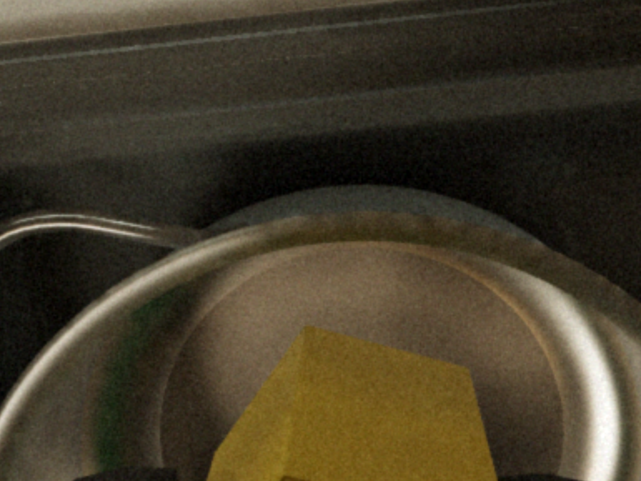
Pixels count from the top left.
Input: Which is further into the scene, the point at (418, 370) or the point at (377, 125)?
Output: the point at (377, 125)
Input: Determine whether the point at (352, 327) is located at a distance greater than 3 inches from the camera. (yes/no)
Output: yes
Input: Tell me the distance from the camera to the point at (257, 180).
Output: 6.8 inches
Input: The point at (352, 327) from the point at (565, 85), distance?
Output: 3.0 inches
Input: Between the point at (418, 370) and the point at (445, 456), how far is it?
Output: 0.9 inches
